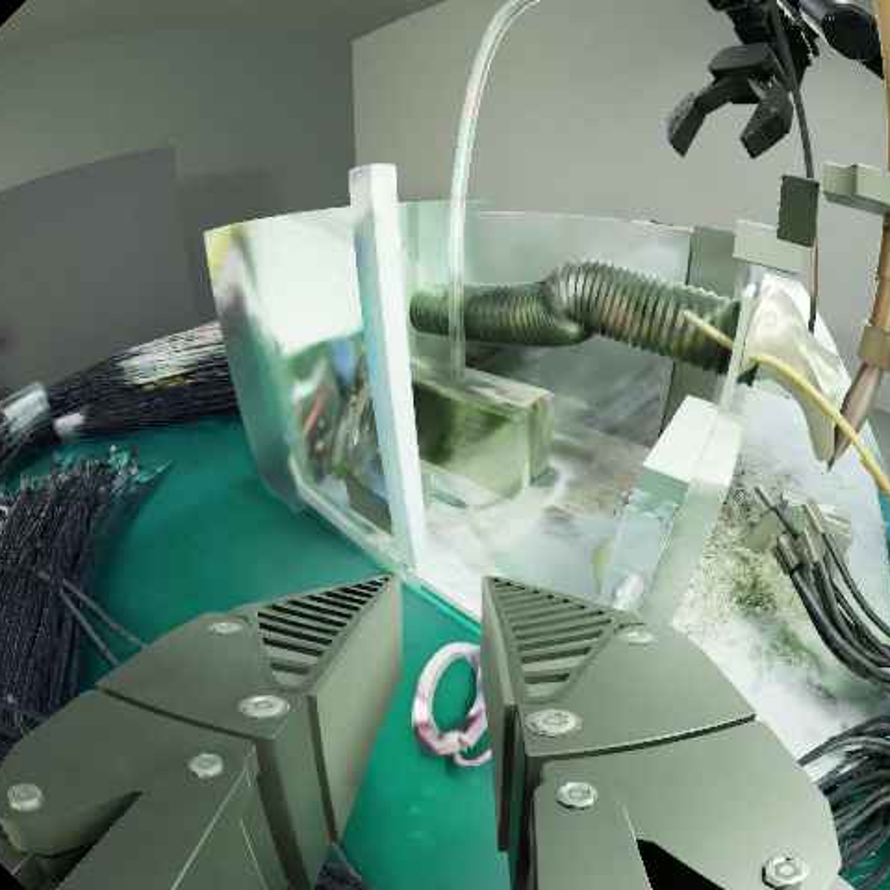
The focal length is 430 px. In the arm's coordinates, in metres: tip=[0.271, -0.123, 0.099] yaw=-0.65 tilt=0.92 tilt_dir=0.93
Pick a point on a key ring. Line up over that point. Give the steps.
Key ring: pixel (431, 740)
Going straight down, the gripper lands at: (454, 737)
Error right in the image ≈ -0.009 m
Error up in the image ≈ -0.004 m
Image right, in the arm's axes = (cos(yaw), sin(yaw)) = (cos(-0.65), sin(-0.65)) = (0.796, -0.605)
Image up, in the arm's axes = (-sin(yaw), cos(yaw)) = (0.605, 0.796)
Move = error right × image right + error up × image up = -0.009 × (0.796, -0.605) + (-0.004) × (0.605, 0.796) = (-0.010, 0.002) m
Goal = tip + move = (0.271, -0.123) + (-0.010, 0.002) = (0.261, -0.121) m
Length of the move = √((-0.010)² + 0.002²) = 0.010 m
Lined up before the move (within 0.02 m)? 0.010 < 0.02, so yes
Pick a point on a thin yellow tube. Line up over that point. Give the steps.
Thin yellow tube: pixel (872, 464)
Going straight down, the gripper lands at: (454, 737)
Error right in the image ≈ 0.170 m
Error up in the image ≈ 0.034 m
Image right, in the arm's axes = (cos(yaw), sin(yaw)) = (cos(-0.65), sin(-0.65)) = (0.796, -0.605)
Image up, in the arm's axes = (-sin(yaw), cos(yaw)) = (0.605, 0.796)
Move = error right × image right + error up × image up = 0.170 × (0.796, -0.605) + 0.034 × (0.605, 0.796) = (0.156, -0.076) m
Goal = tip + move = (0.271, -0.123) + (0.156, -0.076) = (0.427, -0.199) m
Length of the move = √(0.156² + (-0.076)²) = 0.174 m
Lined up before the move (within 0.02 m)? 0.174 ≥ 0.02, so no
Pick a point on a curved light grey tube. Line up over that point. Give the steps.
Curved light grey tube: pixel (492, 34)
Going straight down, the gripper lands at: (454, 737)
Error right in the image ≈ 0.024 m
Error up in the image ≈ 0.178 m
Image right, in the arm's axes = (cos(yaw), sin(yaw)) = (cos(-0.65), sin(-0.65)) = (0.796, -0.605)
Image up, in the arm's axes = (-sin(yaw), cos(yaw)) = (0.605, 0.796)
Move = error right × image right + error up × image up = 0.024 × (0.796, -0.605) + 0.178 × (0.605, 0.796) = (0.127, 0.127) m
Goal = tip + move = (0.271, -0.123) + (0.127, 0.127) = (0.398, 0.004) m
Length of the move = √(0.127² + 0.127²) = 0.180 m
Lined up before the move (within 0.02 m)? 0.180 ≥ 0.02, so no
